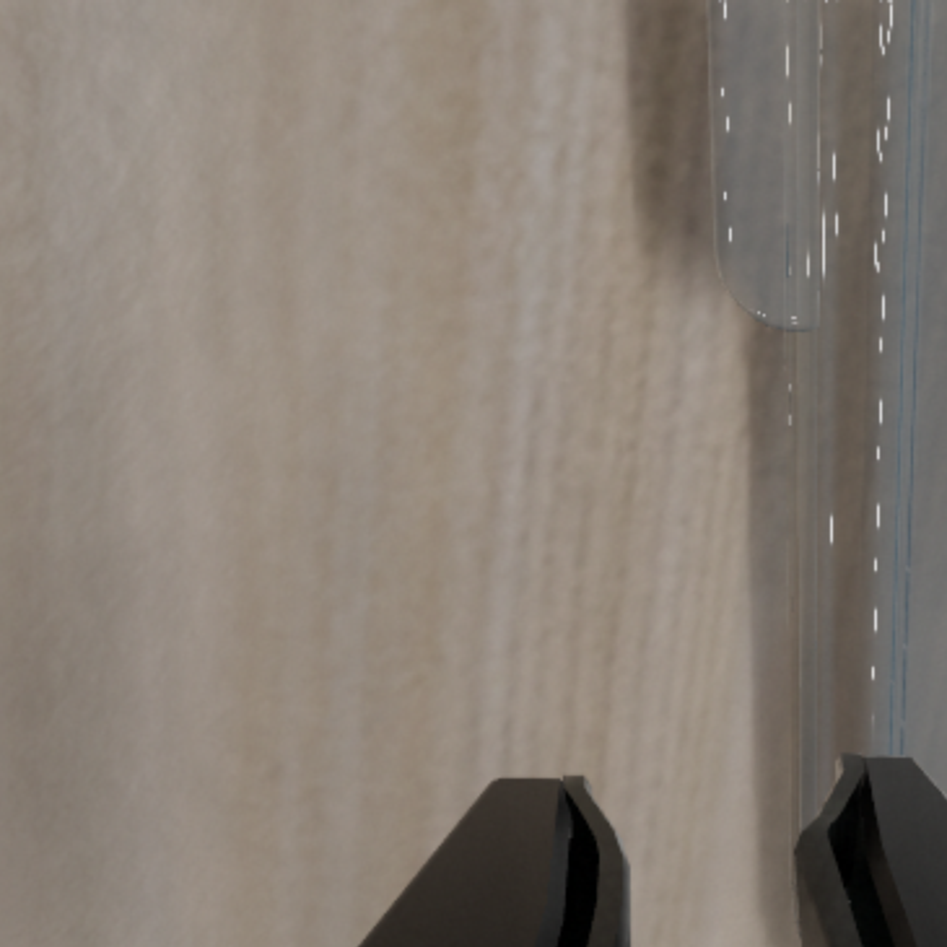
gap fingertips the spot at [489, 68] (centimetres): 5.4
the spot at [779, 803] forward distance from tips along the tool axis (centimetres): 6.5
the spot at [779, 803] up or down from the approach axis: down
